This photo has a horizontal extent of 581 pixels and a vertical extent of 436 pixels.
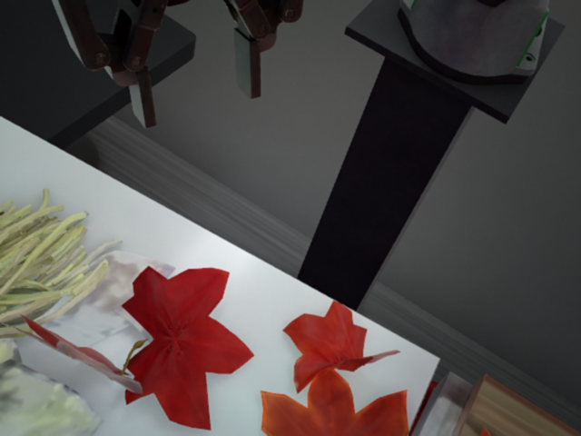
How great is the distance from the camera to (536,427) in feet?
2.04

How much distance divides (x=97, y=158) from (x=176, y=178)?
0.597 feet

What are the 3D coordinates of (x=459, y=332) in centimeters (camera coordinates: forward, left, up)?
(157.0, -37.0, -25.1)

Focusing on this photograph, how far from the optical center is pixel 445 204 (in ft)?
5.86

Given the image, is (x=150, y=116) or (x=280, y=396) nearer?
(x=150, y=116)

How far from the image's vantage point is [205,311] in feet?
1.96

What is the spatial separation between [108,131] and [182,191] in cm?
24.1

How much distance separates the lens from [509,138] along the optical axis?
6.496 ft

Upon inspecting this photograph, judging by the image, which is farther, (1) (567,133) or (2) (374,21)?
(1) (567,133)

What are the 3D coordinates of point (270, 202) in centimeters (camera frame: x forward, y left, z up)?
(167.9, 4.6, 3.7)

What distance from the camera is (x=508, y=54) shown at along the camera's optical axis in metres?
0.84

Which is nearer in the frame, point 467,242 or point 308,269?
point 308,269

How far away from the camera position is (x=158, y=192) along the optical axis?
1.63m

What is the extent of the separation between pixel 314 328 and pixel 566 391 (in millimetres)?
1117

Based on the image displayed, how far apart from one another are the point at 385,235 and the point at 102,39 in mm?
852

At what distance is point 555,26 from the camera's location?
976mm

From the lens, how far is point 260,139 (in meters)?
1.79
